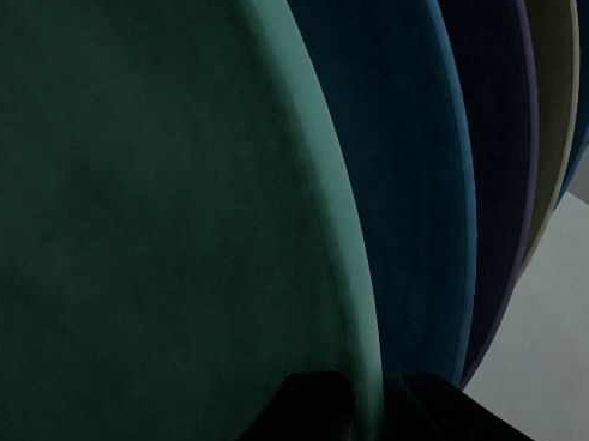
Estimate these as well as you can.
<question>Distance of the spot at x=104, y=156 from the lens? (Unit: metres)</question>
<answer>~0.101 metres</answer>
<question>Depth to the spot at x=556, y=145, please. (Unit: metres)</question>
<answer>~0.171 metres</answer>
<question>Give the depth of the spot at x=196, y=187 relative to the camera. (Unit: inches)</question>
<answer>~3.8 inches</answer>
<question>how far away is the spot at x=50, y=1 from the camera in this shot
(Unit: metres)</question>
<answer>~0.097 metres</answer>
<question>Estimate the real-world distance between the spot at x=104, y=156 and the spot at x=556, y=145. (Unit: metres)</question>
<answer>~0.107 metres</answer>
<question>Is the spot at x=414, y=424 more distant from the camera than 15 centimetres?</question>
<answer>nope</answer>
